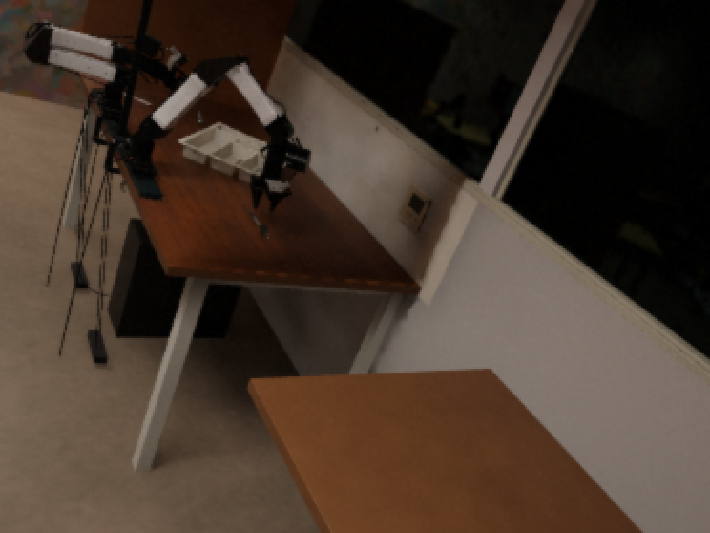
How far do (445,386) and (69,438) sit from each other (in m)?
1.191

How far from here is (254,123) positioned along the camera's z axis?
3058mm

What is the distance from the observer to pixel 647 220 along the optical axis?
55.75 inches

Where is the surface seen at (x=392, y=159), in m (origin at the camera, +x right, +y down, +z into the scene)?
(0.145, -0.387, 2.250)

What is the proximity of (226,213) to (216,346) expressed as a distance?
0.838 metres

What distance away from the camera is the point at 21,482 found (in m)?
1.835

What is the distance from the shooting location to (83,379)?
7.417ft

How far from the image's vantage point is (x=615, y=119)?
1.521 m

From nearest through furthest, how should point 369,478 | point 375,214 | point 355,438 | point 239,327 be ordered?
point 369,478, point 355,438, point 375,214, point 239,327

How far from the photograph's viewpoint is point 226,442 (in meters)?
2.202

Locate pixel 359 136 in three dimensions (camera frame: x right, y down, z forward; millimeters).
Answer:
(32, -506, 2445)

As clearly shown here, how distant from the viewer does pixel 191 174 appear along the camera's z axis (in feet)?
7.198

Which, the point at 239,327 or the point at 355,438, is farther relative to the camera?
the point at 239,327

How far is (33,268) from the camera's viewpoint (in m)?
2.739

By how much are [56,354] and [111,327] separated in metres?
0.260

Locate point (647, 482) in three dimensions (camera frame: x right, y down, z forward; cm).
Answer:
(66.5, 49.0, 130.6)

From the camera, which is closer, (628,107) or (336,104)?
(628,107)

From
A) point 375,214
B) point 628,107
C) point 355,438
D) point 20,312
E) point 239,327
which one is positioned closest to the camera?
point 355,438

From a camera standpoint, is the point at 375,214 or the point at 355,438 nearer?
the point at 355,438

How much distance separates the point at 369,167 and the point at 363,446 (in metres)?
1.341

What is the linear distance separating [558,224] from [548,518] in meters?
0.784

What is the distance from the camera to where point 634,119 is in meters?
1.473

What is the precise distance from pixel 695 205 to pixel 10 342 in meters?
2.204
